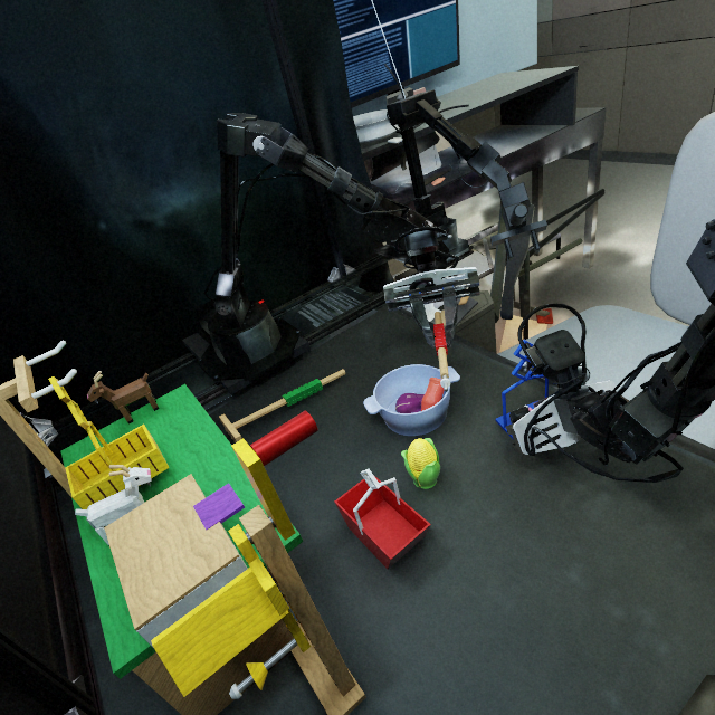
How far into the scene is the white box at 196,561, counting from the camera, in mm? -> 403 millimetres
i need the depth for the bucket at 397,520
I need it in mm. -> 621 millimetres
Taking depth into account, what's the distance between the rod at 441,349 and the brown goat at 132,391, in mm? -> 437 millimetres
what depth is the brown goat at 132,391 at
I need it in mm. -> 650 millimetres
the depth at the rake at 320,383, in mm? -> 873 millimetres
In this image, which is closer: point 25,599 or point 342,124? -> point 25,599
If I drew a straight line from the white box at 196,561 to the bucket at 397,520, how long would it be, in mm? -> 291 millimetres
Would you say the rod at 441,349 or point 88,684 is farther from the camera? -> the rod at 441,349
